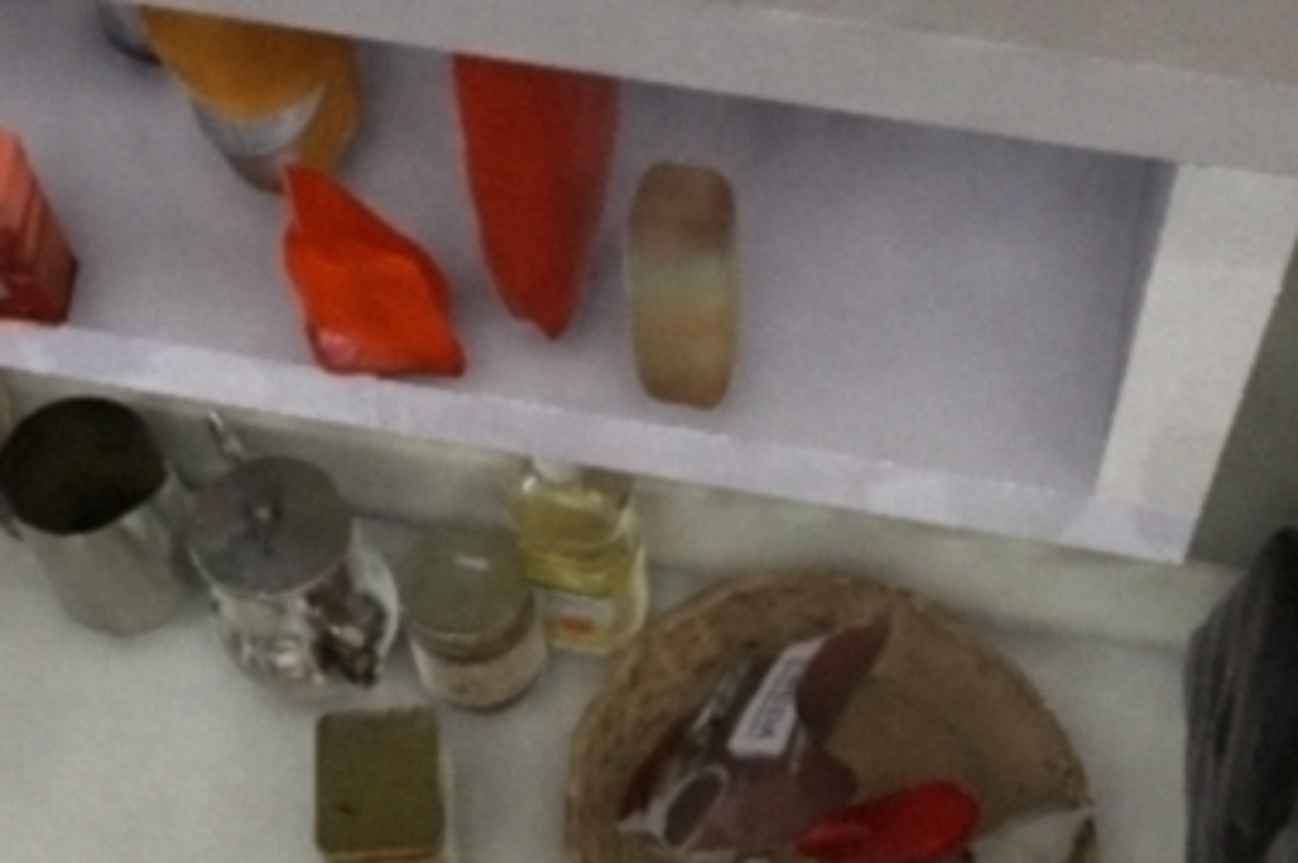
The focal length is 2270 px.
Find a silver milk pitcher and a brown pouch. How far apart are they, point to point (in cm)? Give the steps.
Silver milk pitcher: at (118, 494), depth ≈ 141.4 cm
Brown pouch: at (775, 761), depth ≈ 120.8 cm
Offset across the image ≈ 43.8 cm
Depth offset = 141.4 − 120.8 = 20.6 cm
Total distance = √(offset across the image² + depth offset²) = √(43.8² + 20.6²) = 48.4 cm
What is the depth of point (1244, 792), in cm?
114.6
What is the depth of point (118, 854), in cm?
132.5
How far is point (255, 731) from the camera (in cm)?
135.4
